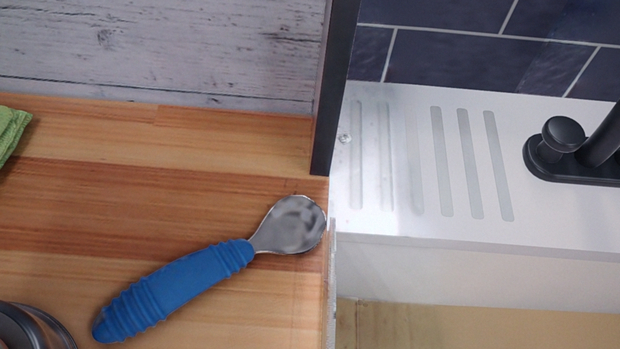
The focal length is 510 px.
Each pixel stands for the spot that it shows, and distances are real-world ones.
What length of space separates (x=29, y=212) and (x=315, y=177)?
0.527 feet

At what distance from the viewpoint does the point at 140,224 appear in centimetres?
28.0

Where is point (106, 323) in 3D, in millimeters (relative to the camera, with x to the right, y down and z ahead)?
(-95, 69, 237)

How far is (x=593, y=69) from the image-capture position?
0.335 m

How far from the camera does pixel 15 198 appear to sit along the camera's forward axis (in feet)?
0.931

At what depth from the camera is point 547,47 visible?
1.054 ft

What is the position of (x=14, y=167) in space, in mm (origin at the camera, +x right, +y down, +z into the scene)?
(-171, -4, 295)

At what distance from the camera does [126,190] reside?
11.47 inches

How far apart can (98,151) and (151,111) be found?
0.042m

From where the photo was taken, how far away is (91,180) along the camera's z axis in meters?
0.294

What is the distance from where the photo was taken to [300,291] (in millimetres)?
266

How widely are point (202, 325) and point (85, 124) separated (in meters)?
0.150

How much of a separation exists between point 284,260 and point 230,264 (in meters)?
0.032

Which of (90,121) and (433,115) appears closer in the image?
(90,121)

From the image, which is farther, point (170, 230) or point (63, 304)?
point (170, 230)

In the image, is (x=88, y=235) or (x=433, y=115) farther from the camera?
(x=433, y=115)

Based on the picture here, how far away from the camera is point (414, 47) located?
326mm

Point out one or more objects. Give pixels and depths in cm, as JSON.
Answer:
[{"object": "spoon", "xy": [144, 299], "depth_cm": 24.2}]
